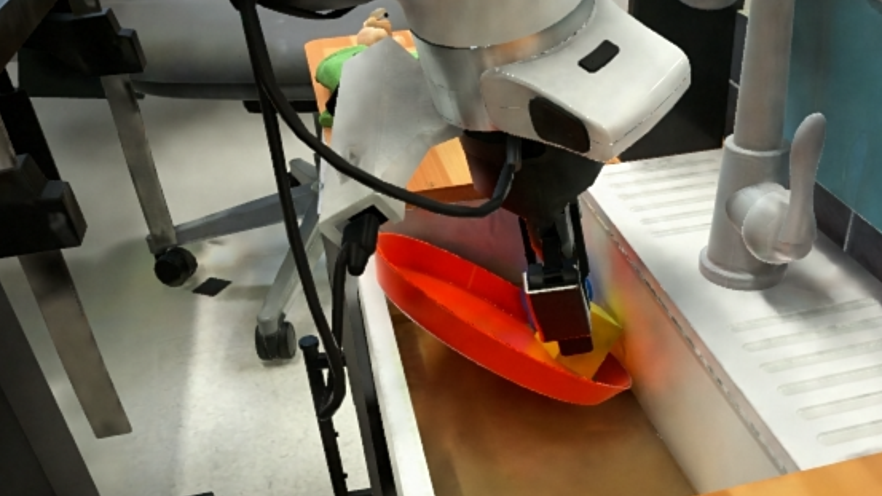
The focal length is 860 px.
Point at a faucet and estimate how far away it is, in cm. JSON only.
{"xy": [755, 125], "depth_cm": 43.6}
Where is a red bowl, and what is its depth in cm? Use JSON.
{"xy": [409, 273], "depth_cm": 57.3}
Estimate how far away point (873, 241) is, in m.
0.484
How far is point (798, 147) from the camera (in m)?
0.398
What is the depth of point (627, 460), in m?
0.509
